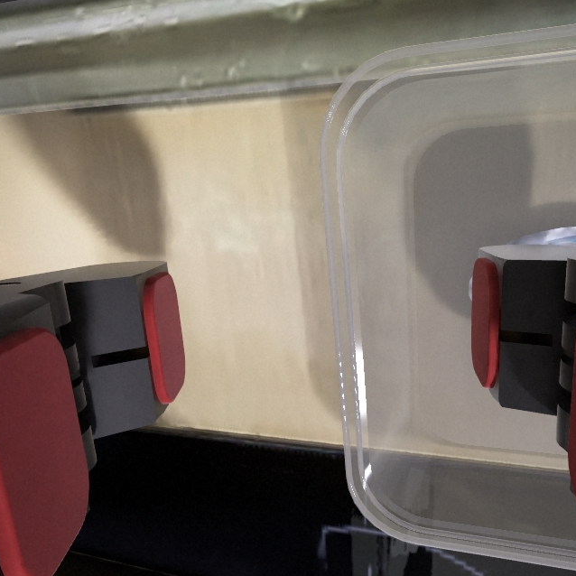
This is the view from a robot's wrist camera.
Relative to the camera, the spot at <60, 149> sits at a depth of 9 in.
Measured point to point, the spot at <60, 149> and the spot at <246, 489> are 7 in apart.
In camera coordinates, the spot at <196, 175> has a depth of 9 in.
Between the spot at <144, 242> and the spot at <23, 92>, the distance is 3 in.
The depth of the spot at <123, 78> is 9 in.
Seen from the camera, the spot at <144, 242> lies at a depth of 9 in.
